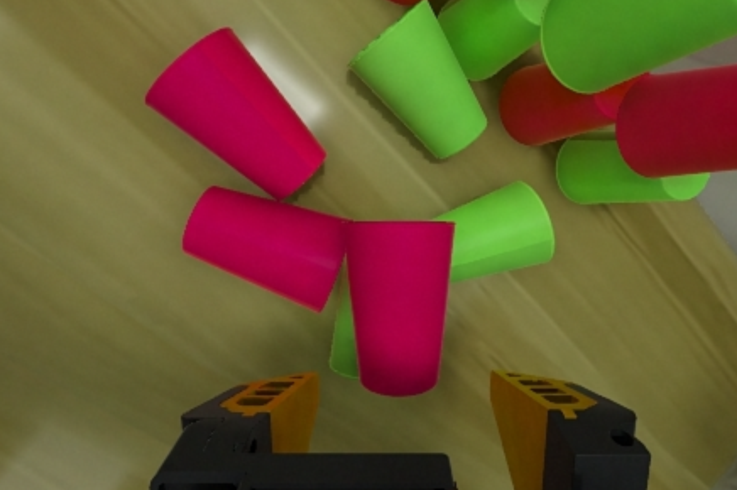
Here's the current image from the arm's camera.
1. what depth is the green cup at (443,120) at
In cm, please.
23.5cm.
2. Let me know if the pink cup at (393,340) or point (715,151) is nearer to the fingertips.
The pink cup at (393,340).
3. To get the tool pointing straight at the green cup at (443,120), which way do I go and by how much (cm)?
Right 2.4cm; up 12.3cm.
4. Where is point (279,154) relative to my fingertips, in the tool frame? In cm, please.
Left 6.8cm; up 10.3cm; forward 5.0cm.
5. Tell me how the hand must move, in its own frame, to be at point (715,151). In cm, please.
Right 14.4cm; up 10.6cm; forward 2.1cm.
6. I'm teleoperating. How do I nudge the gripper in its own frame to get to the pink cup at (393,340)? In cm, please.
Left 0.6cm; up 1.8cm; forward 0.9cm.
